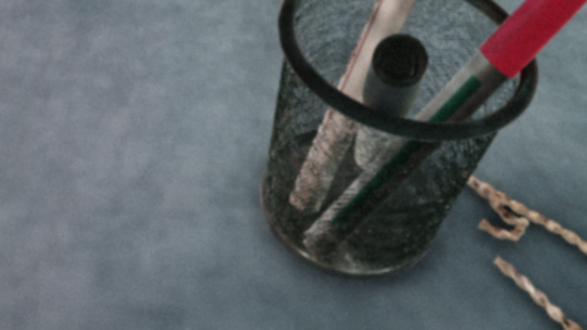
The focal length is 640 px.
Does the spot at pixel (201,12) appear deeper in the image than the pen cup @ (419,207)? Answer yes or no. yes
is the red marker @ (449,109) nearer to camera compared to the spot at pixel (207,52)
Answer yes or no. yes
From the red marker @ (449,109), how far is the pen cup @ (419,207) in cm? Around 4 cm.
